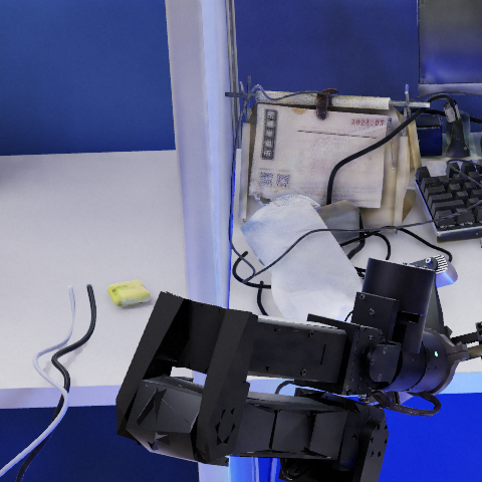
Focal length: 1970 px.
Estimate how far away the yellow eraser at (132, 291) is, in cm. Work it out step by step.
Real span ≈ 4.2 cm
Endpoints: (110, 296), (147, 289)
Apparent span = sqrt((147 - 110)^2 + (296 - 289)^2) = 38 px
Distance from the camera = focal length * real span / apparent span = 1970 * 4.2 / 38 = 217.7 cm
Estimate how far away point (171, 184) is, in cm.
249.7
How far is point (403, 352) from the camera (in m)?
1.740
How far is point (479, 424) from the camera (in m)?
2.776
